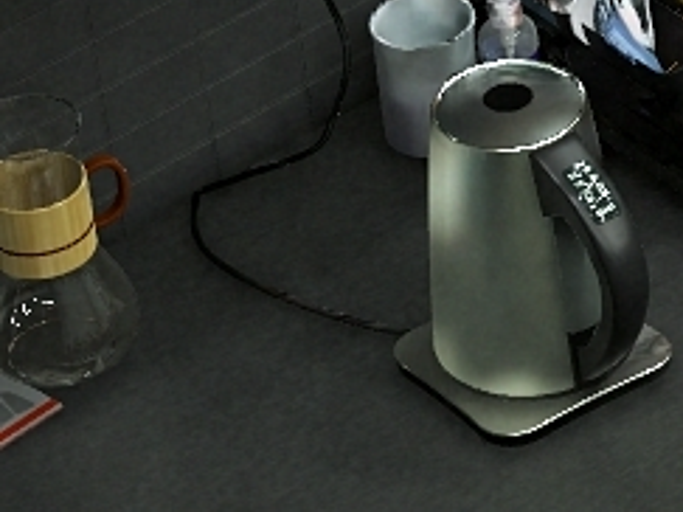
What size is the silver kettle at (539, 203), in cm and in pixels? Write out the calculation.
Actual span ≈ 25.6 cm
Opposite edges: (539, 61), (539, 402)
Apparent span = 402 - 61 = 341 px
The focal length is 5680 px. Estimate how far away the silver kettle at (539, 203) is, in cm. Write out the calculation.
Distance = focal length × actual span / apparent span = 5680 × 25.6 / 341 = 426.4 cm
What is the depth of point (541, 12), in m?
4.614
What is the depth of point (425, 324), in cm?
436.5
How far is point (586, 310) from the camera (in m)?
4.239
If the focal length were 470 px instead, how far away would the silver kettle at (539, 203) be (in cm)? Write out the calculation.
Distance = focal length × actual span / apparent span = 470 × 25.6 / 341 = 35.3 cm
